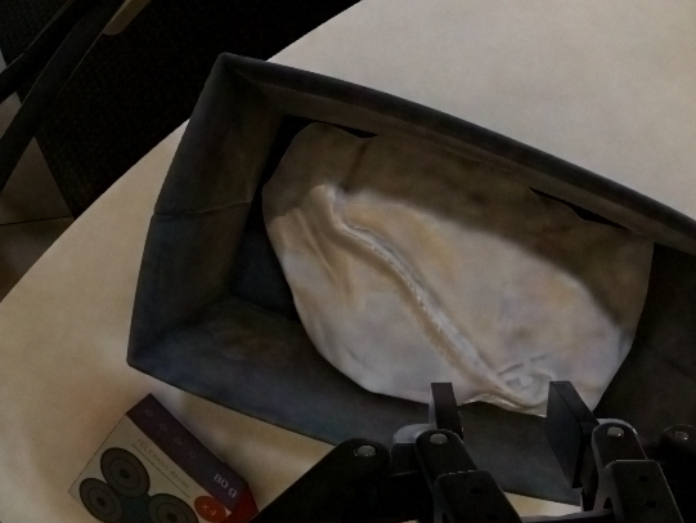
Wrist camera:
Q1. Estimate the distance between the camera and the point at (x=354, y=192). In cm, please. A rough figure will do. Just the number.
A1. 24

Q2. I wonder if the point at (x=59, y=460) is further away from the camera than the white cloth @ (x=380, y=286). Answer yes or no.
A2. Yes

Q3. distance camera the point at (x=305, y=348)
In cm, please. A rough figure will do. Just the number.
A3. 29

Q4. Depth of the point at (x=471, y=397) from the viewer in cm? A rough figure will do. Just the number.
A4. 26

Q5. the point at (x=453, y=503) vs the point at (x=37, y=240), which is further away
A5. point at (x=37, y=240)

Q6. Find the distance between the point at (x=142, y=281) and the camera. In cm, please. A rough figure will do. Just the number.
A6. 20

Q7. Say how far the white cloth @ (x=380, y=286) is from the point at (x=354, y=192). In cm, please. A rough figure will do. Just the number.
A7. 5

